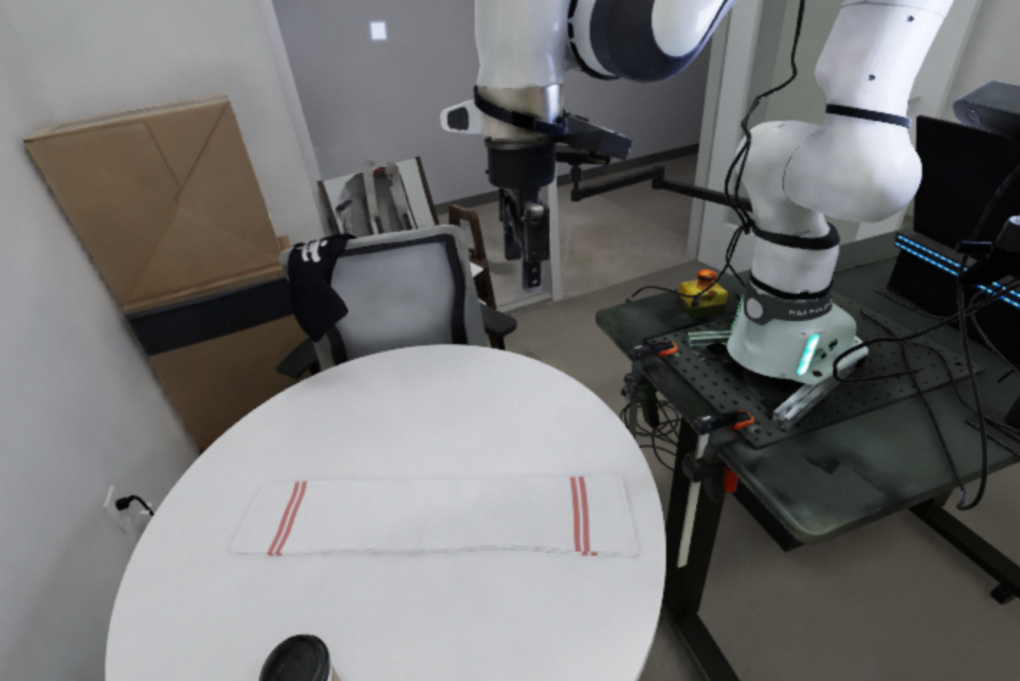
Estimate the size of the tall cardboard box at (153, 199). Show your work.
Real span ≈ 56.8 cm
Edges: (129, 109), (177, 290)
Apparent span = √((177 - 129)² + (290 - 109)²) = 187 px
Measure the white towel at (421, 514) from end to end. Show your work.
Real span ≈ 66.7 cm
Edges: (246, 513), (630, 516)
Apparent span = √((630 - 246)² + (516 - 513)²) = 384 px
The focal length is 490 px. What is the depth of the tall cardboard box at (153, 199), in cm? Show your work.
Distance = focal length × real span / apparent span = 490 × 56.8 / 187 = 148.8 cm
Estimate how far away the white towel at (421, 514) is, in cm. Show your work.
Distance = focal length × real span / apparent span = 490 × 66.7 / 384 = 85.1 cm
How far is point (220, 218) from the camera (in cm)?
160.7
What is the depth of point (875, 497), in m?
0.665
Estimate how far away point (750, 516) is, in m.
1.562
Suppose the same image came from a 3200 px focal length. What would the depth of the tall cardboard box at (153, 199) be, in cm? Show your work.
Distance = focal length × real span / apparent span = 3200 × 56.8 / 187 = 972.0 cm
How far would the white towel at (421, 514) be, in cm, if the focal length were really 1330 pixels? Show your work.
Distance = focal length × real span / apparent span = 1330 × 66.7 / 384 = 231.0 cm
